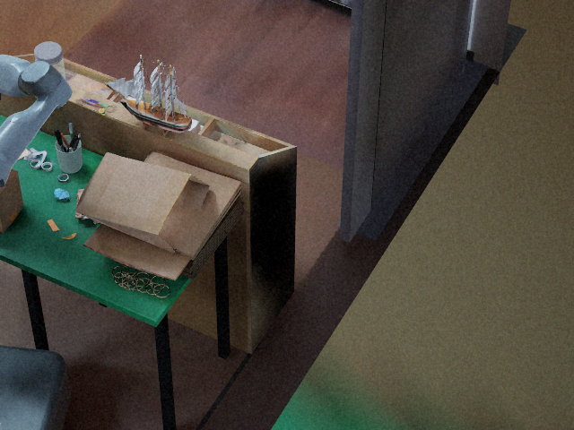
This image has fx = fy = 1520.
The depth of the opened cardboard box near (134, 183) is 441 cm.
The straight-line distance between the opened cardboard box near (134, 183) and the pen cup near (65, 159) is 38 cm.
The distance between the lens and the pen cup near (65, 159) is 470 cm.
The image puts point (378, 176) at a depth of 556 cm.
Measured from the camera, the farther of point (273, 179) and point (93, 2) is point (93, 2).
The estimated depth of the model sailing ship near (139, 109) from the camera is 459 cm.
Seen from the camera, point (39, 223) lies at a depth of 461 cm.
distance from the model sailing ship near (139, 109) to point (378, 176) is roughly 126 cm
